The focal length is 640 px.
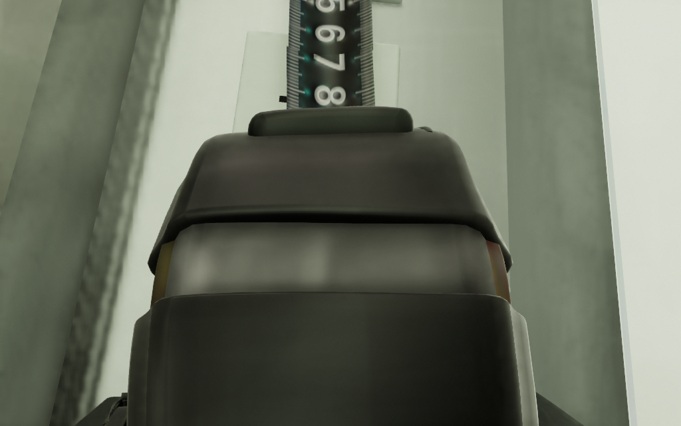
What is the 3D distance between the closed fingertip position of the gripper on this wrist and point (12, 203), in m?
0.076

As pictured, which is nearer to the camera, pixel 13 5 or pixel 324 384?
pixel 324 384

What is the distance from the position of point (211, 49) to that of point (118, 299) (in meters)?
0.081

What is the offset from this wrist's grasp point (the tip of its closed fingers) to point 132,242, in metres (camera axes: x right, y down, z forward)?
(-0.053, -0.023, 0.079)

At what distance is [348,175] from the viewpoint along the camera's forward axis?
7.5cm

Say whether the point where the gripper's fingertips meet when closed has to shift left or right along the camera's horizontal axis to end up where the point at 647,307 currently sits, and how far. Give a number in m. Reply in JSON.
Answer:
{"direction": "right", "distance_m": 0.058}

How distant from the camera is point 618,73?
0.129m

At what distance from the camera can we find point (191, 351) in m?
0.062

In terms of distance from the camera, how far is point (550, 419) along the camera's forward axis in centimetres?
7.8

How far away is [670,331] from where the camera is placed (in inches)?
4.35

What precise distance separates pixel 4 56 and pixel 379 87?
0.359 feet

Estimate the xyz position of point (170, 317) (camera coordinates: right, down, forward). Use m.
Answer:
(-0.017, 0.011, 0.064)

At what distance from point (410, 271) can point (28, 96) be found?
3.38 inches

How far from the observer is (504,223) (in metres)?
0.183

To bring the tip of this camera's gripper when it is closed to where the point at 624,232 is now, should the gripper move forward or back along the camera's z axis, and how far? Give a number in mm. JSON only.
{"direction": "forward", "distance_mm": 22}

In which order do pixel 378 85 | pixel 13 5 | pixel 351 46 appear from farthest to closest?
1. pixel 378 85
2. pixel 351 46
3. pixel 13 5

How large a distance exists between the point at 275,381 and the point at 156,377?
0.012 m

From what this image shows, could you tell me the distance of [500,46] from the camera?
0.205 meters

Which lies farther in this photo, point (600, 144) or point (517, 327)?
point (600, 144)

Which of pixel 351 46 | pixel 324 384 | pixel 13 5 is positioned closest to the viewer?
pixel 324 384

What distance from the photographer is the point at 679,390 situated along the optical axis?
0.350 feet

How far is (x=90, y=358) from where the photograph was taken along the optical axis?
16.2 cm

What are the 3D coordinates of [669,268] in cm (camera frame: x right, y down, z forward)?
(5.9, 1.0, 11.5)

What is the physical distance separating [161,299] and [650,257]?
89 millimetres

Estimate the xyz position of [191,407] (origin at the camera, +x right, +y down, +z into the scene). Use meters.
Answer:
(-0.014, 0.018, 0.060)
